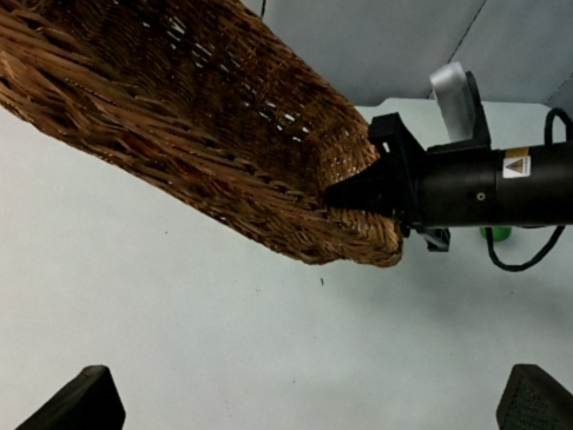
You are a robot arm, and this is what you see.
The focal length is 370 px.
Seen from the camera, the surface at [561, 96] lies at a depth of 95.9 cm.
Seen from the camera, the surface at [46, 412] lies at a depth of 7.6 cm.
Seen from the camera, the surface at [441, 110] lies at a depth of 30.4 cm.
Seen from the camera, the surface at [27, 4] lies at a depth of 22.1 cm.
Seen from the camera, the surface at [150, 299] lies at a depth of 38.1 cm.
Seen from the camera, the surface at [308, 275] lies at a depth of 44.2 cm.
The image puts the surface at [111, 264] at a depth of 39.7 cm.
